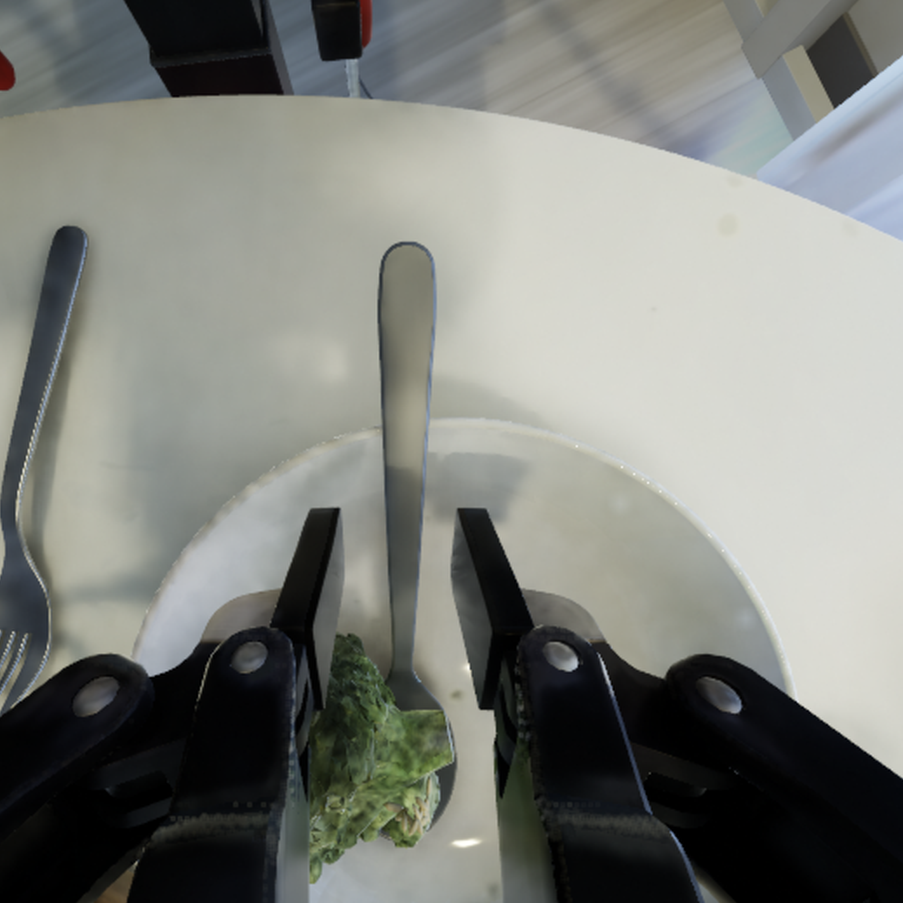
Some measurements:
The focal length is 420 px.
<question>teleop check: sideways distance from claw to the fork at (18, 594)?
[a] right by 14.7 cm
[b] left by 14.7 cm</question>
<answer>b</answer>
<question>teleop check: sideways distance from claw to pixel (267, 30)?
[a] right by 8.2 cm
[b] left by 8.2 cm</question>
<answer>b</answer>
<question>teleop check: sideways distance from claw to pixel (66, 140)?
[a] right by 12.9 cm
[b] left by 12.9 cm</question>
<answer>b</answer>
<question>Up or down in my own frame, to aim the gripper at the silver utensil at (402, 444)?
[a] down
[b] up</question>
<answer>b</answer>
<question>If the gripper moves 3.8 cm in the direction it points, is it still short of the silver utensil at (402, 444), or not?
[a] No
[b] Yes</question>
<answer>a</answer>
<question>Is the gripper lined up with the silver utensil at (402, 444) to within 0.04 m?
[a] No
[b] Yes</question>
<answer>b</answer>
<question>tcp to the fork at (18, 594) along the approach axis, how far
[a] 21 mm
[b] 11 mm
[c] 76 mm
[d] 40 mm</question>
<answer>d</answer>
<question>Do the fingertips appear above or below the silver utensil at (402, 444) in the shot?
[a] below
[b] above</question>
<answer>a</answer>
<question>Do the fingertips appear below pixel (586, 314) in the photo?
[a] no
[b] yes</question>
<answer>b</answer>
